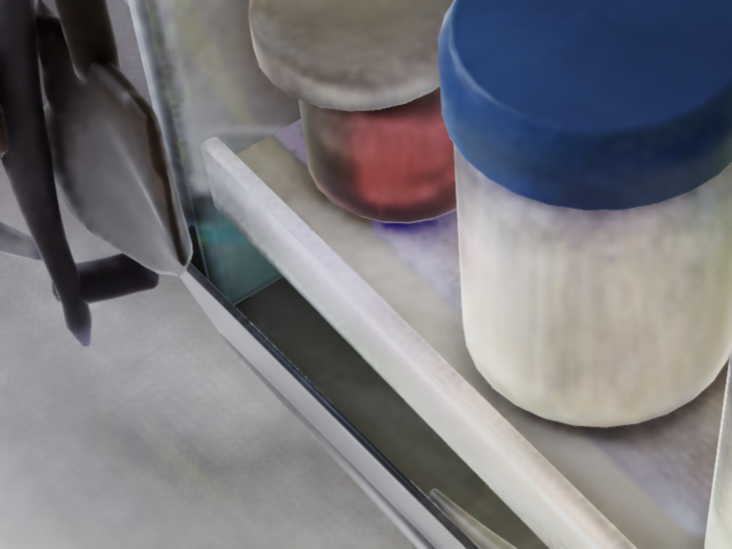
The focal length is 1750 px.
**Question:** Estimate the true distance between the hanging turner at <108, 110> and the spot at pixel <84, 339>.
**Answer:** 16.0cm.

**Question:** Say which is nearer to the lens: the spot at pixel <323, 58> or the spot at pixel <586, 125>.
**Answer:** The spot at pixel <586, 125>.

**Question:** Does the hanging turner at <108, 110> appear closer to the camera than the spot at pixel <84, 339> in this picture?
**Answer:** Yes.

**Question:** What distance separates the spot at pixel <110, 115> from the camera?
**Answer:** 44.1cm.

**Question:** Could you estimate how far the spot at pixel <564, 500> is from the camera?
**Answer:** 41.7cm.

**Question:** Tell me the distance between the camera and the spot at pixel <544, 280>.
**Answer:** 40.7cm.

